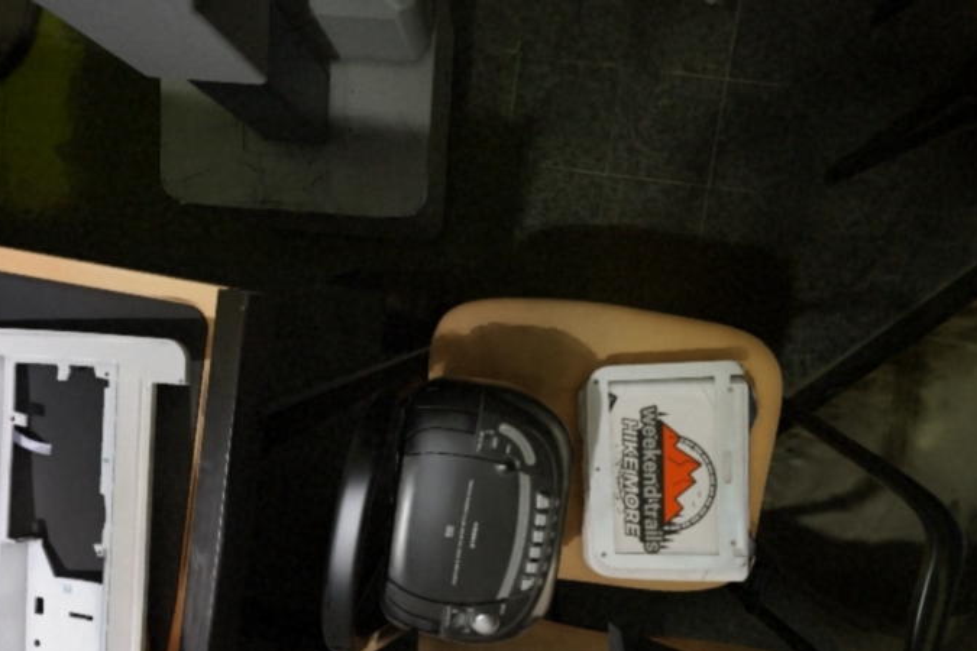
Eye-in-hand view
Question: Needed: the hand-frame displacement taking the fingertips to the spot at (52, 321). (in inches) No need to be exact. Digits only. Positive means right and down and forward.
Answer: (-11, -6, +3)

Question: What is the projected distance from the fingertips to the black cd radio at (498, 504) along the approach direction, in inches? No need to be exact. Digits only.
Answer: 8

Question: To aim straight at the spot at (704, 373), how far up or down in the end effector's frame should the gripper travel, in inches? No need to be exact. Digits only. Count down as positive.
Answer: -4

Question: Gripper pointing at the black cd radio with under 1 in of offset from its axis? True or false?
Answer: true

